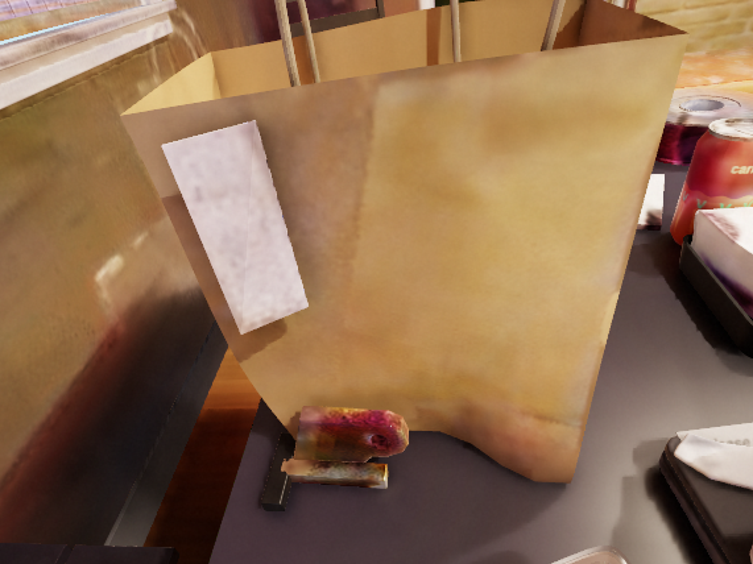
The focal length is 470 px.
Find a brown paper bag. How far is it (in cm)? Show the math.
Location: (474, 207)
Endpoints: (146, 167), (630, 251)
Span in pixels = √((630 − 146)² + (251 − 167)²) = 491 px
Physical span ≈ 23.2 cm
Depth = focal length × physical span / span in pixels = 470 × 23.2 / 491 = 22.2 cm
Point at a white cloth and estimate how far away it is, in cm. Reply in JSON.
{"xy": [702, 457], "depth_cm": 29.1}
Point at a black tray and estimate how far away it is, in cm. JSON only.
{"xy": [745, 334], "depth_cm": 37.9}
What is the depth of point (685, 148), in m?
0.647
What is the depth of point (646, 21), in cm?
17.8
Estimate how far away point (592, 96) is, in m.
0.170
